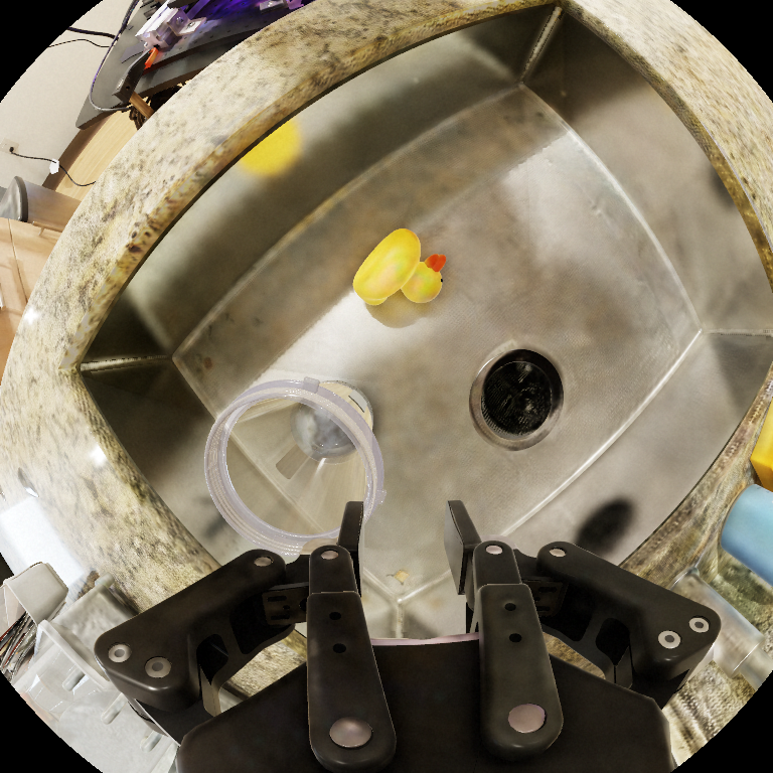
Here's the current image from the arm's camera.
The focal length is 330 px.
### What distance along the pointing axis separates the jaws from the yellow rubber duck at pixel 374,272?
12.8cm.

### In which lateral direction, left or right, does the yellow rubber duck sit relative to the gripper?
Left.

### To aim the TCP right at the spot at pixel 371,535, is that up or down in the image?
Down.

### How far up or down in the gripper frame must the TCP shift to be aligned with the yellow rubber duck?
Up by 13.4cm.

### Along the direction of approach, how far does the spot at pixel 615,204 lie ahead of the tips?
16.6cm.

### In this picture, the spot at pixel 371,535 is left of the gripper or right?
Left.

